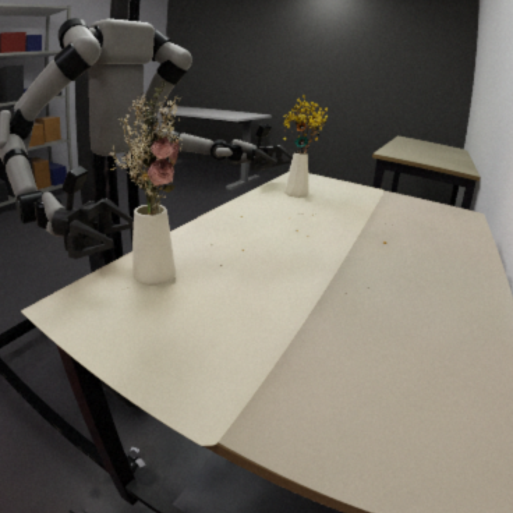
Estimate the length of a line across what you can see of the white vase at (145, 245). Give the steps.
True size ≈ 6.8 cm
Opposite edges: (132, 245), (171, 245)
Apparent size = 171 − 132 = 39 px
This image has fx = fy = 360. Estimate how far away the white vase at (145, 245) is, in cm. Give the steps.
Distance = focal length × true size / apparent size = 360 × 6.8 / 39 = 62.8 cm
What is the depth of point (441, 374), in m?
0.429
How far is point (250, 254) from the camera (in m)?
0.747
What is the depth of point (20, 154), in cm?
72.3
